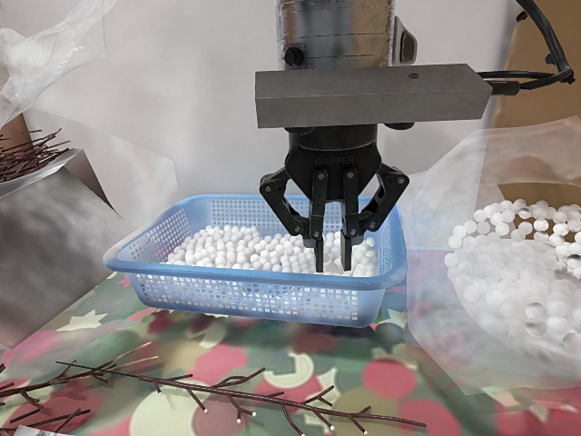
the spot at column 359, row 260 camera range: 38.6 centimeters
the spot at column 419, row 106 camera range: 20.2 centimeters
the blue plastic basket at pixel column 369, row 298 camera range: 28.5 centimeters
